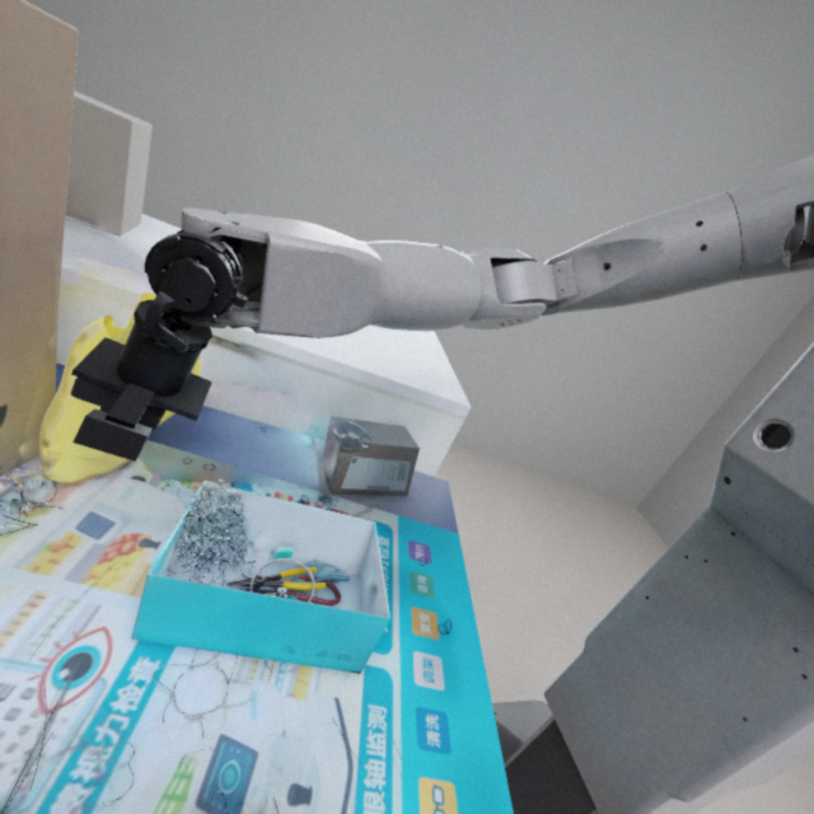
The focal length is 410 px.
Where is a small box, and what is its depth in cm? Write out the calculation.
Pixel: (379, 466)
Opposite edges: (323, 453), (415, 466)
Span in pixels = √((415 - 323)² + (466 - 453)²) = 93 px
Physical span ≈ 19.6 cm
Distance from the camera = focal length × physical span / span in pixels = 410 × 19.6 / 93 = 86.4 cm
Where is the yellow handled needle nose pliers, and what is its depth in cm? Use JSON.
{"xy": [270, 580], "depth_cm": 57.2}
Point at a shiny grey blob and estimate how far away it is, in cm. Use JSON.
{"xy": [351, 436], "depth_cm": 78.4}
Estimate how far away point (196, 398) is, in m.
0.405
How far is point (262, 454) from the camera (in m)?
0.826
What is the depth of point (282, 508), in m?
0.600
